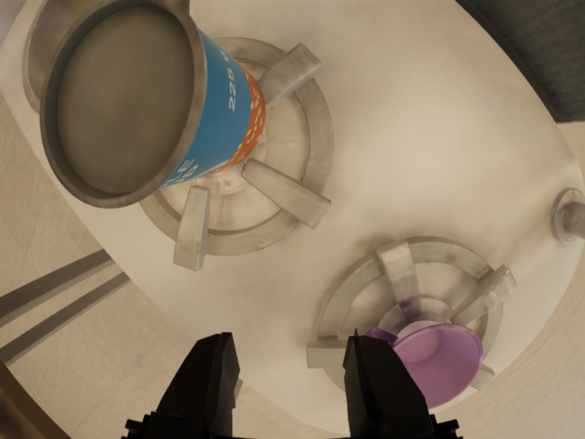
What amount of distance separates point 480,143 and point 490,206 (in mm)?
40

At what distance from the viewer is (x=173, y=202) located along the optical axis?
0.580 ft

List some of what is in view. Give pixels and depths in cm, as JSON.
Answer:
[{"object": "metal can", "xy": [148, 68], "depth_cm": 6.9}]

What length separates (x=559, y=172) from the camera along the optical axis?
14.4 centimetres

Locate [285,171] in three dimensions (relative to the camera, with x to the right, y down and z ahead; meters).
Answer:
(-0.004, -0.027, 0.165)

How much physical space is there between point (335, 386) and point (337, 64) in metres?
0.22

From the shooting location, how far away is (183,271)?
187 mm

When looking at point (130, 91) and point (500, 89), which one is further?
point (500, 89)

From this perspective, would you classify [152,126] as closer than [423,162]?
Yes

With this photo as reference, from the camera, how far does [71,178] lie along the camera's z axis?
0.248ft

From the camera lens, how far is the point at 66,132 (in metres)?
0.08

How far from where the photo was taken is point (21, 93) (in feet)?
0.58

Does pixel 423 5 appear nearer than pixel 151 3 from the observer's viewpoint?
No

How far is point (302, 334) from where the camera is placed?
0.611ft

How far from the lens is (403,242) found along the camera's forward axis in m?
0.14

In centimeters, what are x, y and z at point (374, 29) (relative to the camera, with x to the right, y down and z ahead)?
(4.8, -11.1, 14.4)

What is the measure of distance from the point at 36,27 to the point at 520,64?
1.496 ft

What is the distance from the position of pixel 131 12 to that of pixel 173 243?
14.6 cm
